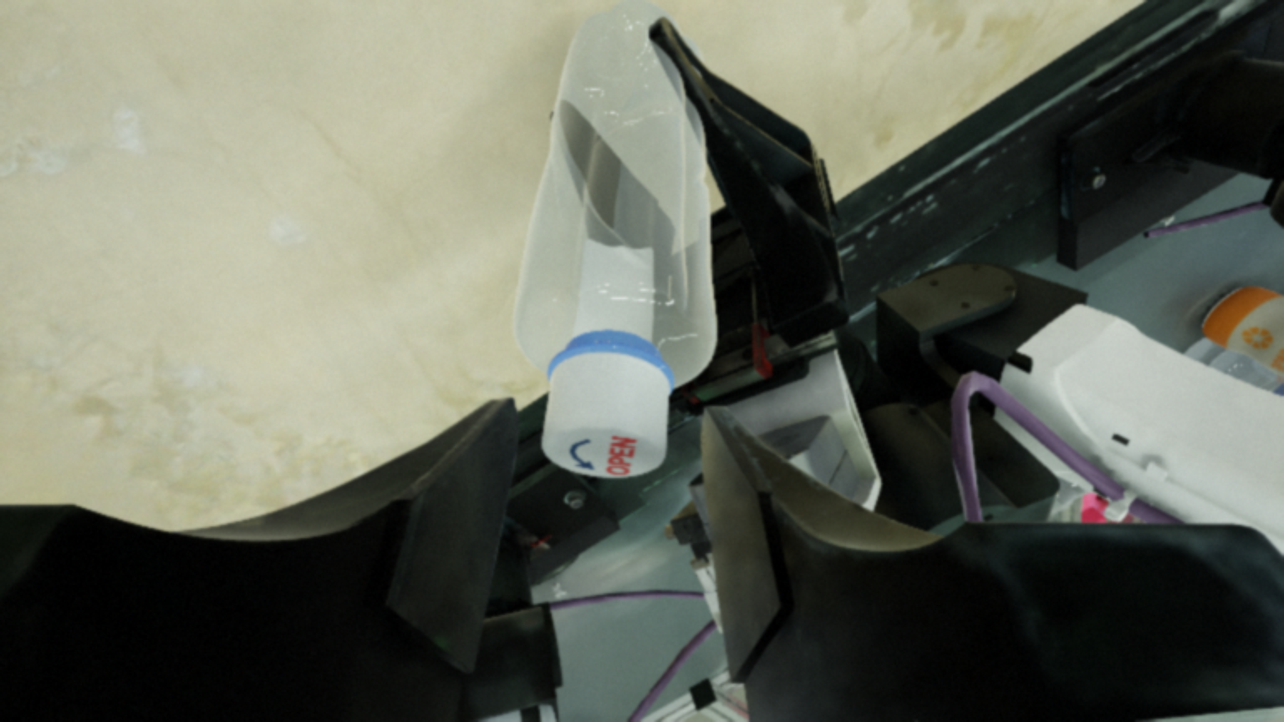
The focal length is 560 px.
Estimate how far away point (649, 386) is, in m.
0.130
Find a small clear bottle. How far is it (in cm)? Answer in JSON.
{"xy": [609, 289], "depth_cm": 12.8}
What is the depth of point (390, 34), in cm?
25.3
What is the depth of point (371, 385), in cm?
35.4
